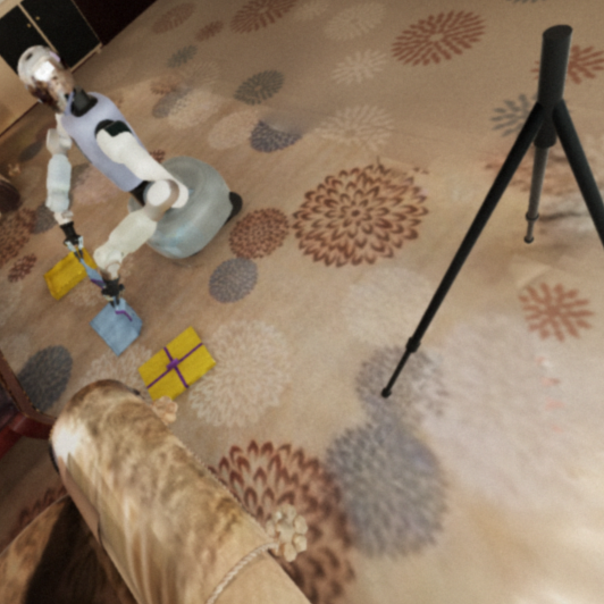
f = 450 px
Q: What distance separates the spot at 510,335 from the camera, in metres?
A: 1.57
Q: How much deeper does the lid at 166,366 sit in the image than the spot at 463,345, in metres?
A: 0.26
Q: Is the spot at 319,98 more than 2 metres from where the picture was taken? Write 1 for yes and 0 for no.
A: 1
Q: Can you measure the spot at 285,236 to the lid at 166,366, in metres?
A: 0.79
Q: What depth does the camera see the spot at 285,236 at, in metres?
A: 2.09
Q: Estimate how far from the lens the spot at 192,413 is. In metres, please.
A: 1.77
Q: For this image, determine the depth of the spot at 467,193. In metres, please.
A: 1.91
